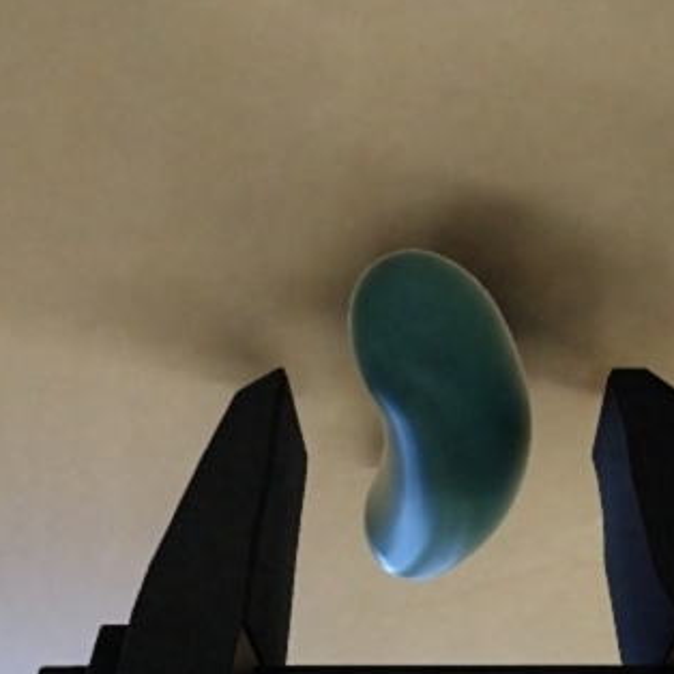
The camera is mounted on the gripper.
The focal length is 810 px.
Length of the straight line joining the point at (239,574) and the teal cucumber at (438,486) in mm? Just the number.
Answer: 30
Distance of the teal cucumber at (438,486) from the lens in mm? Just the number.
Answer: 115
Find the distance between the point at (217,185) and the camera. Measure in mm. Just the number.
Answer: 109
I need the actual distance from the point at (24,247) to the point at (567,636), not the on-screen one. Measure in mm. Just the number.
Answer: 172
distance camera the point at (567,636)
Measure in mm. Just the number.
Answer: 222
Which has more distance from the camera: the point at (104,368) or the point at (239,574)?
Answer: point at (104,368)
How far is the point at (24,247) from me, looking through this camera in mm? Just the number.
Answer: 121
